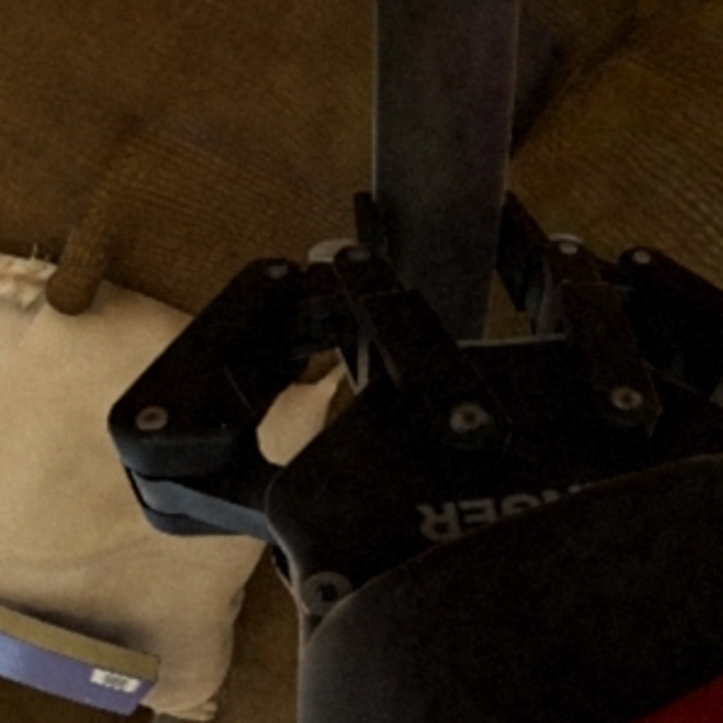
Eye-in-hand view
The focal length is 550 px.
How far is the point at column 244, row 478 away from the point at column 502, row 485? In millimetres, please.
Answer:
about 39 mm
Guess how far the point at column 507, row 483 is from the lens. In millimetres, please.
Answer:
about 76 mm
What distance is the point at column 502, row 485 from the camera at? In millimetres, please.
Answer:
about 76 mm
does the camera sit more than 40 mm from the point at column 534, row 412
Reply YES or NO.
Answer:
YES
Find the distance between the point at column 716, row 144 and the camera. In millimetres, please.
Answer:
about 150 mm
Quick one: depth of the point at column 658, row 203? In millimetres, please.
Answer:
about 168 mm
